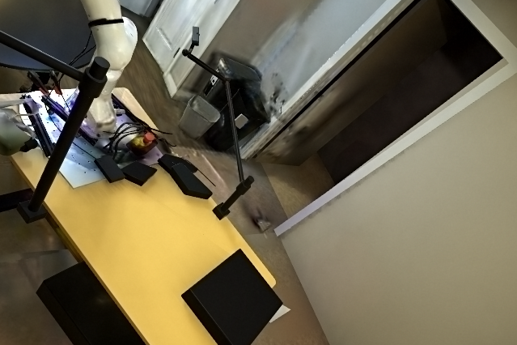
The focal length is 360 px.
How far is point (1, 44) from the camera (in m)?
1.47
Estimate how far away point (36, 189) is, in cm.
103.7
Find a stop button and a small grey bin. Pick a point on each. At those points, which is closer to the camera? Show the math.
Stop button: pixel (139, 149), depth: about 154.1 cm
Small grey bin: pixel (193, 120), depth: about 303.6 cm
Compare the depths: 154.1 < 303.6
Closer to the camera: stop button
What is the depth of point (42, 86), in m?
1.40
